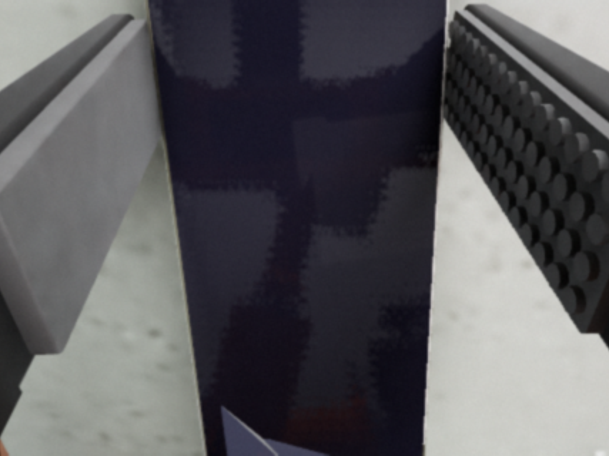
<question>Camera distance of point <13, 335>? No need to be exact.</question>
<answer>2 inches</answer>
<question>Which lies at a shorter distance from the camera: point <546, 255> or point <149, 89>?</question>
<answer>Point <546, 255></answer>
<question>How far from point <489, 42> is point <149, 89>? No need to be exact.</question>
<answer>2 inches</answer>
<question>Tell me the distance from the viewpoint to point <489, 42>. No need to be exact.</question>
<answer>3 inches</answer>
<question>Report the depth value at point <435, 223>. No need to be exact.</question>
<answer>4 inches</answer>
<question>I want to know how far point <99, 73> is from the camera. No need to be exact.</question>
<answer>3 inches</answer>
<question>Point <606, 76> to point <546, 255>, how far? No need to be exact.</question>
<answer>1 inch</answer>
